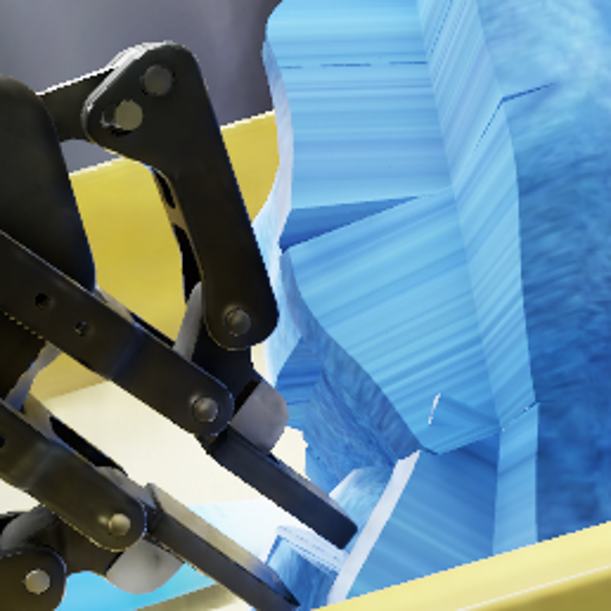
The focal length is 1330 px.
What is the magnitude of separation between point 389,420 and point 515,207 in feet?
0.144

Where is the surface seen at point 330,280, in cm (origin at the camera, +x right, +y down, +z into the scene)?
(0.4, -0.4, 24.3)

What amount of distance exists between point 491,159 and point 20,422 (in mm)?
98

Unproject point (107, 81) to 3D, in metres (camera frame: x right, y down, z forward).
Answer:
(-0.036, -0.041, 0.244)

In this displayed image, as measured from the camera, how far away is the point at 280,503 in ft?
0.881

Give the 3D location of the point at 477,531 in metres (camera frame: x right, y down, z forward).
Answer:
(0.029, 0.038, 0.225)

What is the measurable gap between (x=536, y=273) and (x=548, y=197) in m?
0.012

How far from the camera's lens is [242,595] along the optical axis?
27.0 cm

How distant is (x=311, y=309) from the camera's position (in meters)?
0.242

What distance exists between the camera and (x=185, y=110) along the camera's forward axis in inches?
9.72

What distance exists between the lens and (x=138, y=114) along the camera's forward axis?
0.800 ft

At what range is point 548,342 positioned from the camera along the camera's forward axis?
0.212 metres

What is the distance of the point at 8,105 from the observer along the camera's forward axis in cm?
24.0

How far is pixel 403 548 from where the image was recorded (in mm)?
227

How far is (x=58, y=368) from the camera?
68.1 centimetres
